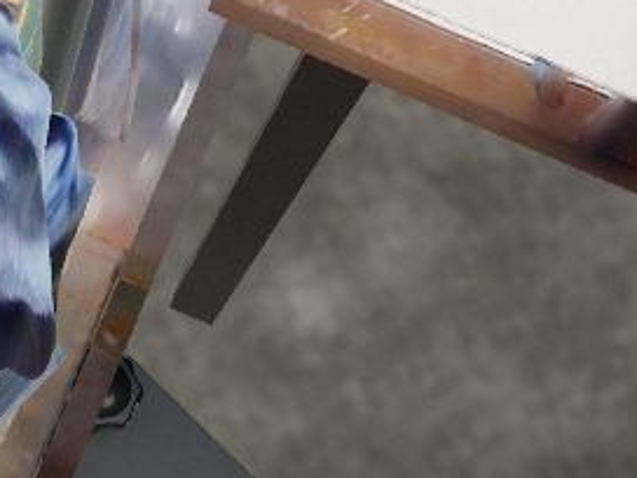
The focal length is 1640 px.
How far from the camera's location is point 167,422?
132.0 cm

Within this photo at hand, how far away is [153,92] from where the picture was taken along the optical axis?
40.67 inches

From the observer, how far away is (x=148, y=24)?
1047 mm

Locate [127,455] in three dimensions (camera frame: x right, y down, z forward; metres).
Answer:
(-0.153, 0.174, 1.304)

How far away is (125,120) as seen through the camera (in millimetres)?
990

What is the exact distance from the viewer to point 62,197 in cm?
53.2

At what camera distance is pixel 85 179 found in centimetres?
55.3

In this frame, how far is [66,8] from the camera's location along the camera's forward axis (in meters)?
0.742

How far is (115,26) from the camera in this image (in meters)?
0.989

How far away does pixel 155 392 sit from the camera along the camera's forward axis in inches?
52.22
